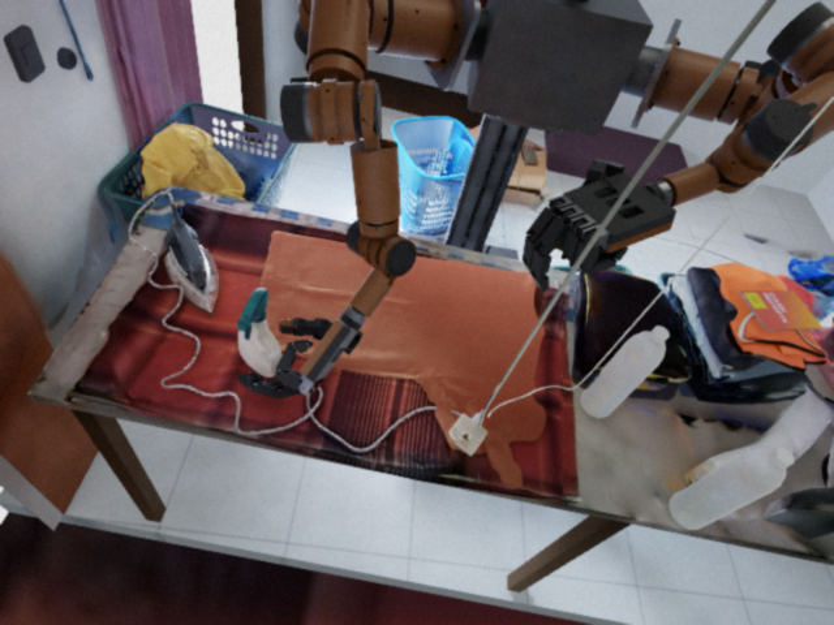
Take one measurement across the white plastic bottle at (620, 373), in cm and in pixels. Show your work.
Real size ~ 7.3 cm
Edge pixels: (609, 362), (635, 387)
Apparent size = sqrt((635 - 609)**2 + (387 - 362)**2) = 36 px
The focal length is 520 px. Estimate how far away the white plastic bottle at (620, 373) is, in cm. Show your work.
Depth = focal length * real size / apparent size = 520 * 7.3 / 36 = 105.4 cm
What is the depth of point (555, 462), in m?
1.076
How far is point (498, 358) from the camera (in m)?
1.221
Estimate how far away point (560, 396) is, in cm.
118.9
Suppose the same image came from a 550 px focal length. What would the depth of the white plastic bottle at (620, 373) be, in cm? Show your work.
Depth = focal length * real size / apparent size = 550 * 7.3 / 36 = 111.5 cm
